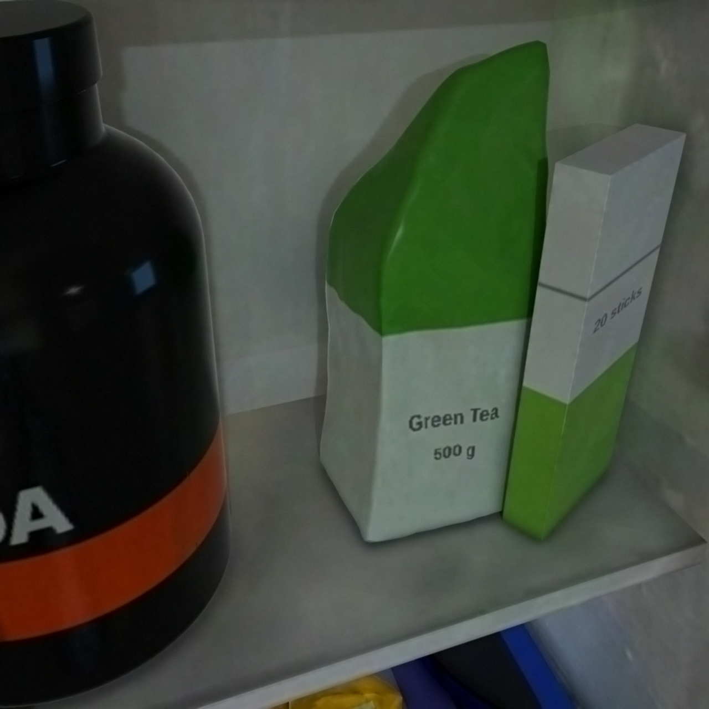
| range offset the point at (x=377, y=707) behind the point at (x=75, y=374) | 32cm |
| range offset the point at (x=486, y=71) behind the point at (x=39, y=49) | 11cm |
| the point at (x=70, y=29) observed depth | 29cm |
| measured depth of the point at (x=139, y=477) | 34cm |
| depth to the point at (x=83, y=520) | 33cm |
| real distance the point at (x=39, y=49) to the point at (x=486, y=71) | 21cm |
| the point at (x=83, y=520) to the point at (x=70, y=29) straight line | 19cm |
